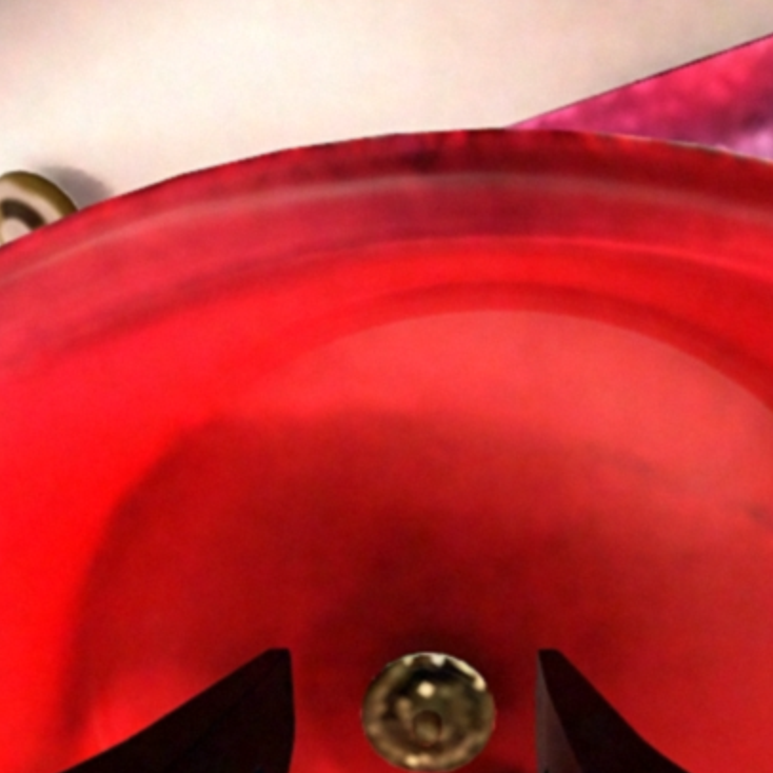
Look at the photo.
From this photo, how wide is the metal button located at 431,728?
~1.9 cm
